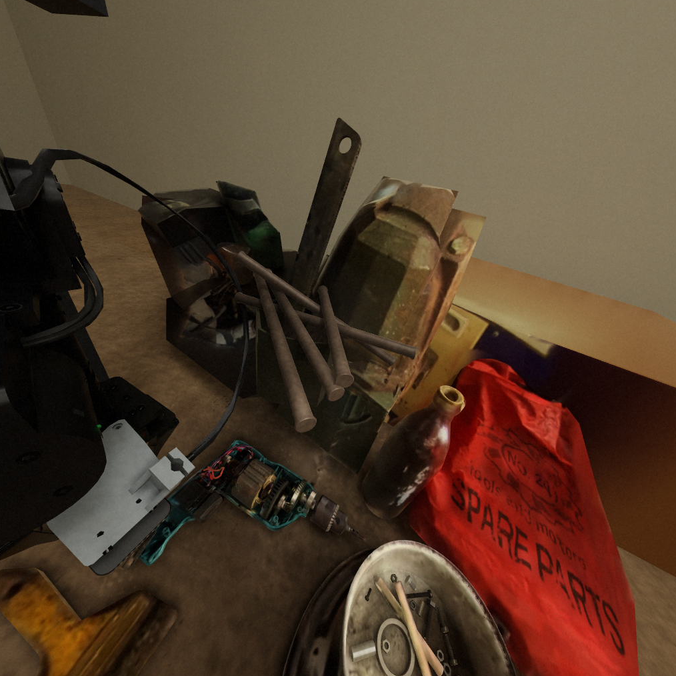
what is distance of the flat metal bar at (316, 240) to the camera Its depth is about 21.3 cm.
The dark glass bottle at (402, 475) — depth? Its depth is about 29.9 cm.
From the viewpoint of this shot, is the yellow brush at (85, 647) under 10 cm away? No
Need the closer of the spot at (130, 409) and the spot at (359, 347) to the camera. the spot at (130, 409)
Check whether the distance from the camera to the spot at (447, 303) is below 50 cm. Yes
